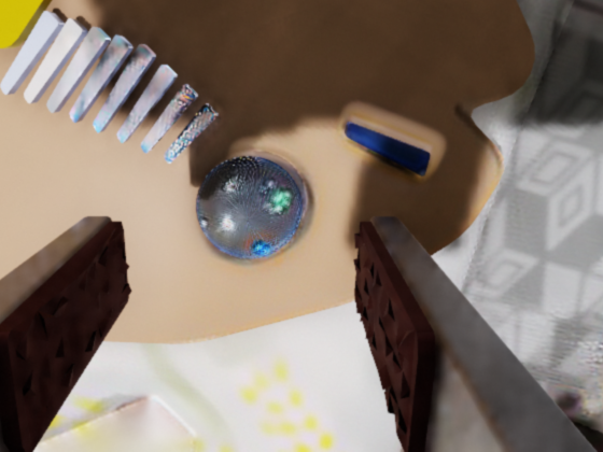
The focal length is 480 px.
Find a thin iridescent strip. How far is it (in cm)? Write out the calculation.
Location: (190, 132)
Endpoints: (164, 156), (213, 108)
Apparent size = sqrt((213 - 164)^2 + (156 - 108)^2) = 69 px
Real size: about 1.8 cm
Depth = focal length * real size / apparent size = 480 * 1.8 / 69 = 12.5 cm
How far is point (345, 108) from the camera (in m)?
0.125
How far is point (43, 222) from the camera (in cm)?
13.4
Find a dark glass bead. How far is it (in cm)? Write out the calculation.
Location: (241, 196)
Endpoints: (195, 207), (302, 207)
Apparent size = 302 - 195 = 107 px
Real size: about 2.8 cm
Depth = focal length * real size / apparent size = 480 * 2.8 / 107 = 12.6 cm
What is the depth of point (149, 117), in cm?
12.6
